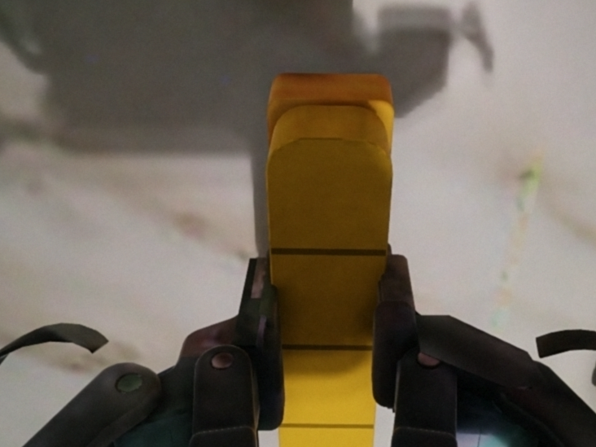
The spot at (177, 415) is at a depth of 13.0 centimetres.
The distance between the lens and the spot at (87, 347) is 13.9 centimetres.
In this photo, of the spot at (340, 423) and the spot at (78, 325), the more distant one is the spot at (340, 423).
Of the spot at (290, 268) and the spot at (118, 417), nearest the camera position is the spot at (118, 417).
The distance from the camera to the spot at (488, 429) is 12.6 centimetres.
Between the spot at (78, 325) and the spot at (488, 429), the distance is 9.2 centimetres.
